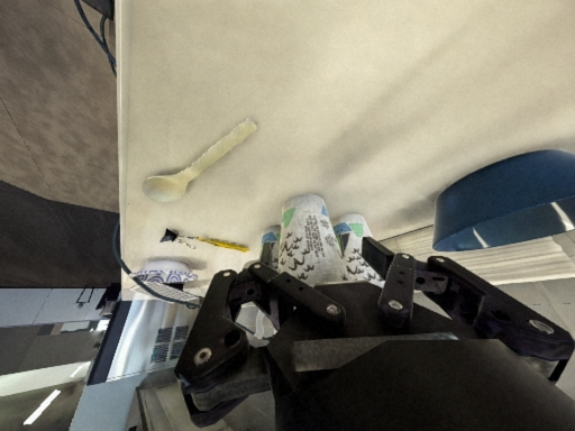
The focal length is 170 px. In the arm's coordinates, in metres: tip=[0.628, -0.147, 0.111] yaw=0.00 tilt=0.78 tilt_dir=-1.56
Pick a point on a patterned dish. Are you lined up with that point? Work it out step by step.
Patterned dish: at (172, 269)
Going straight down, the gripper lands at: (306, 186)
Error right in the image ≈ -0.303 m
Error up in the image ≈ -0.260 m
Image right, in the arm's axes = (cos(yaw), sin(yaw)) = (cos(0.00), sin(0.00)) = (1.000, 0.000)
Image up, in the arm's axes = (-sin(yaw), cos(yaw)) = (0.000, 1.000)
Move = error right × image right + error up × image up = -0.303 × (1.000, 0.000) + (-0.260) × (0.000, 1.000) = (-0.303, -0.260) m
Goal = tip + move = (0.628, -0.147) + (-0.303, -0.260) = (0.325, -0.407) m
Length of the move = √((-0.303)² + (-0.260)²) = 0.399 m
Lined up (within 0.02 m)? 0.399 ≥ 0.02, so no
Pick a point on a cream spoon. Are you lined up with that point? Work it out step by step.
Cream spoon: at (170, 191)
Going straight down, the gripper lands at: (306, 186)
Error right in the image ≈ -0.156 m
Error up in the image ≈ 0.009 m, ignoring height (the point only appears below the landing spot because of the viewpoint)
Image right, in the arm's axes = (cos(yaw), sin(yaw)) = (cos(0.00), sin(0.00)) = (1.000, 0.000)
Image up, in the arm's axes = (-sin(yaw), cos(yaw)) = (0.000, 1.000)
Move = error right × image right + error up × image up = -0.156 × (1.000, 0.000) + 0.009 × (0.000, 1.000) = (-0.156, 0.009) m
Goal = tip + move = (0.628, -0.147) + (-0.156, 0.009) = (0.472, -0.138) m
Length of the move = √((-0.156)² + 0.009²) = 0.156 m
Lined up (within 0.02 m)? 0.156 ≥ 0.02, so no
